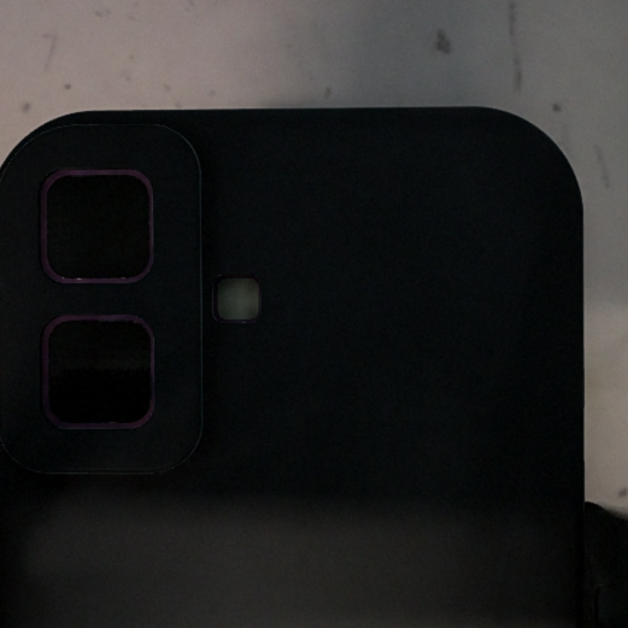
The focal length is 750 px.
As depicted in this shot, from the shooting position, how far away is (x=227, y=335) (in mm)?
93

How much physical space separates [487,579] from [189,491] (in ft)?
0.125

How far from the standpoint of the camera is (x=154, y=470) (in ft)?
0.298

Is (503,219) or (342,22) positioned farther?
(342,22)

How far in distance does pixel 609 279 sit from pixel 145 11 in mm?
112

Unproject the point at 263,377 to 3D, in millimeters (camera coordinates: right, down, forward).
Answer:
(-6, 8, 92)

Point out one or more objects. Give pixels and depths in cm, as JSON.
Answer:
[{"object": "black phone case", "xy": [320, 465], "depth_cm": 9.2}]

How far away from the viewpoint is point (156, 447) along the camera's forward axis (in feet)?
0.298

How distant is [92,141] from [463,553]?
2.65 inches

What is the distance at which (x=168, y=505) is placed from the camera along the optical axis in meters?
0.093

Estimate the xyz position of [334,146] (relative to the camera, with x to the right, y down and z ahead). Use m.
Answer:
(0.003, -0.020, 0.092)

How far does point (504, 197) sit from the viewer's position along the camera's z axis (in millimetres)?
91

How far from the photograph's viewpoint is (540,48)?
0.156 metres

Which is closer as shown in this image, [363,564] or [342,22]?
[363,564]

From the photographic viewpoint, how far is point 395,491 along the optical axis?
0.092 meters

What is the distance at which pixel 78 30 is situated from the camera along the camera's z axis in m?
0.160
